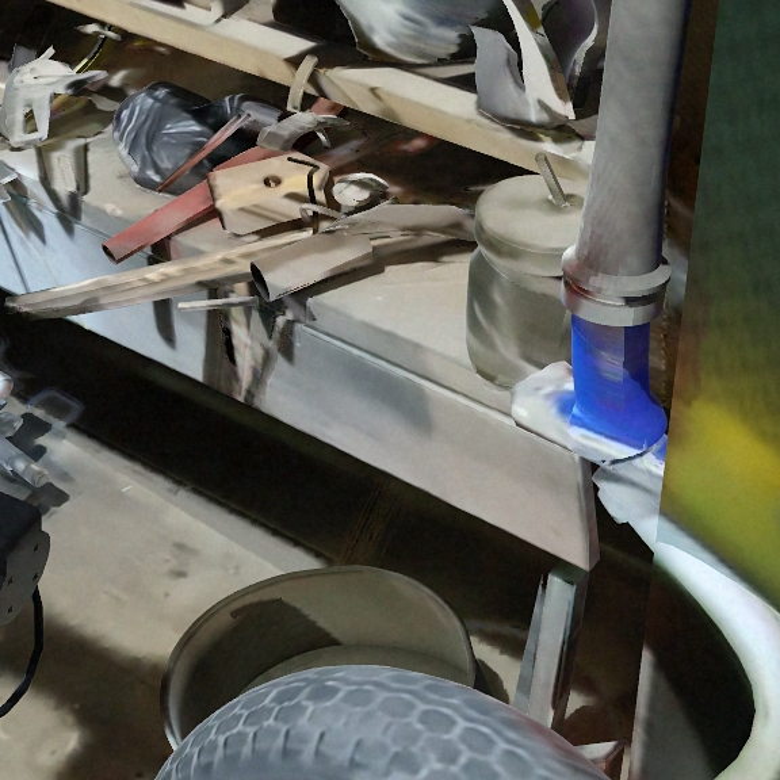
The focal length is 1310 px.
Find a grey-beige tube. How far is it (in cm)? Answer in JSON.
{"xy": [290, 274], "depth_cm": 78.7}
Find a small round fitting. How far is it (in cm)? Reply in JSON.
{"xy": [366, 188], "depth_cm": 83.7}
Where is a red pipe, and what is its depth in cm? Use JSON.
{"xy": [111, 249], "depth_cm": 82.5}
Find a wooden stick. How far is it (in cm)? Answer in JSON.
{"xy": [222, 270], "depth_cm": 81.8}
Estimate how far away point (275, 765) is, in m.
0.719
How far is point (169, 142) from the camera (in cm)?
88.7
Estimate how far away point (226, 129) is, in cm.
86.9
